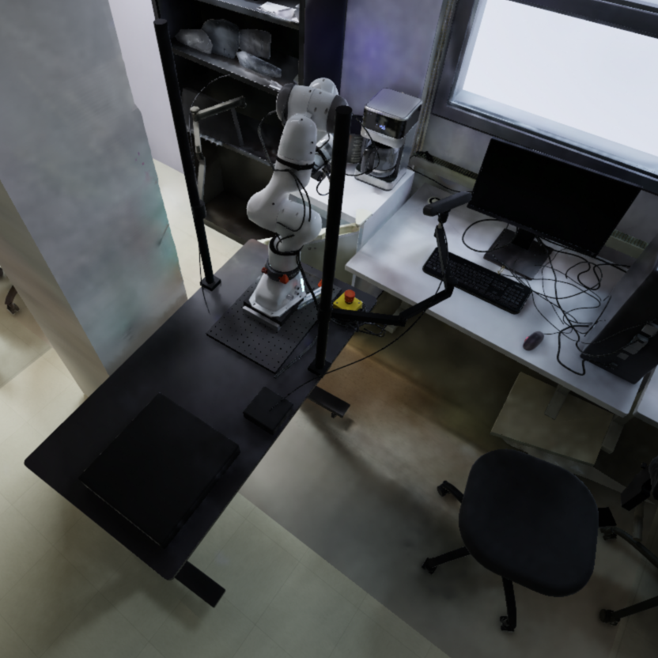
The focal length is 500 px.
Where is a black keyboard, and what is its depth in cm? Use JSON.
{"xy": [497, 289], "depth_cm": 216.1}
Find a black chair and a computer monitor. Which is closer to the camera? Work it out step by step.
Black chair: pixel (554, 550), depth ≈ 177.3 cm
Computer monitor: pixel (528, 196), depth ≈ 203.2 cm
Compare the depths: 177.3 < 203.2
Answer: black chair
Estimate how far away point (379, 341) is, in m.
2.89
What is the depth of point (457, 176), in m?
2.44
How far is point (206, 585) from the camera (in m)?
2.05
